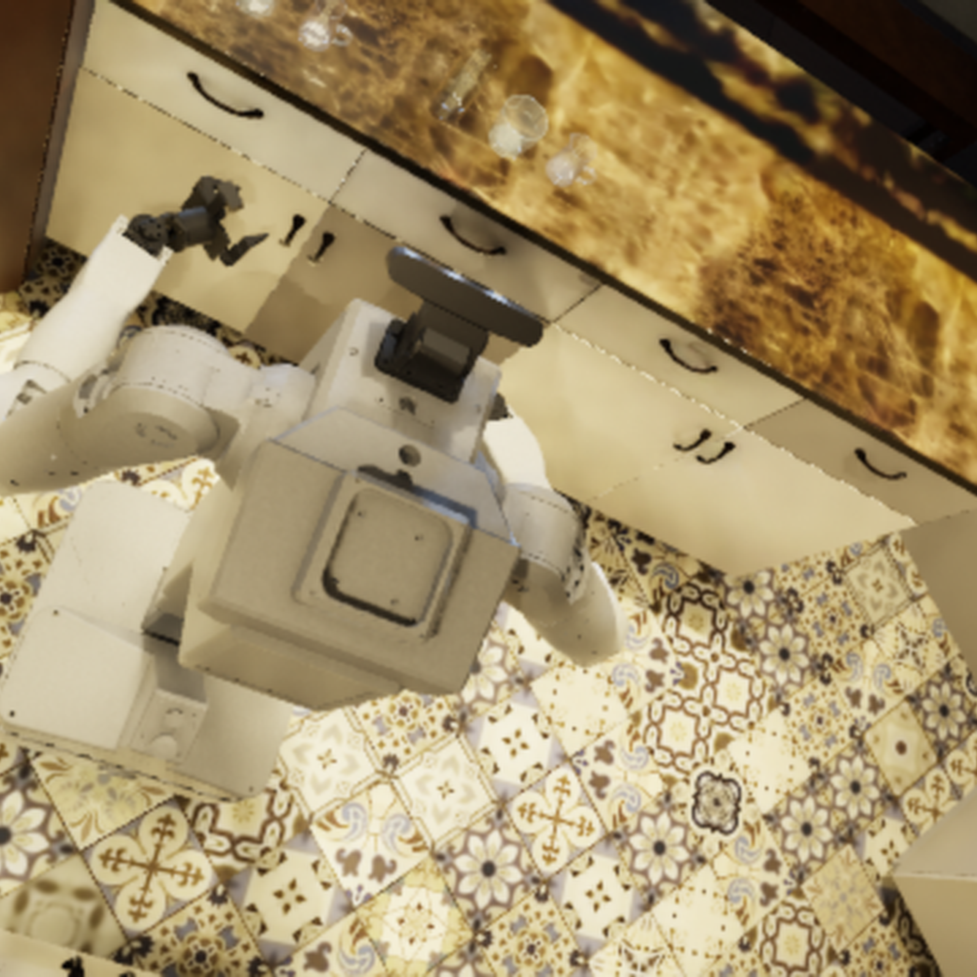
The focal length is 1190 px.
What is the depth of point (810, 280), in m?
2.21
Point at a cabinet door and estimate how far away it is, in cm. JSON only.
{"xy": [747, 527], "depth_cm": 277.7}
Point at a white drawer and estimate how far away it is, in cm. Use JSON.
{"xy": [701, 370], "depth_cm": 216.3}
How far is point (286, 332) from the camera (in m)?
2.55
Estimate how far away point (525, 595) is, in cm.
142.7
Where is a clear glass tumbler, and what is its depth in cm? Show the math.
Location: (522, 134)
Endpoints: (493, 149), (539, 103)
Size in pixels = sqrt((539 - 493)**2 + (149 - 103)**2) = 65 px
True size ~ 10.4 cm
Depth = focal length * true size / size in pixels = 1190 * 10.4 / 65 = 190.4 cm
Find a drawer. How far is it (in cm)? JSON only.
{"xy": [826, 432], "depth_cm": 227.5}
